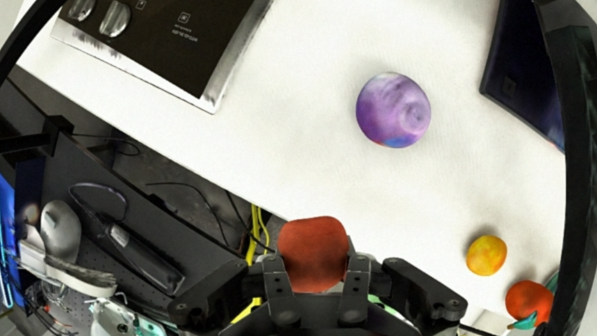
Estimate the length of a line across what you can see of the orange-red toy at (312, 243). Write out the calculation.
True size ≈ 4.8 cm
Opposite edges: (306, 218), (324, 290)
Size in the image = √((324 − 306)² + (290 − 218)²) = 74 px
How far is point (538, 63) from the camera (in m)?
0.226
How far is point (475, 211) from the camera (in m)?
0.282
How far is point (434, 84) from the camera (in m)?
0.252
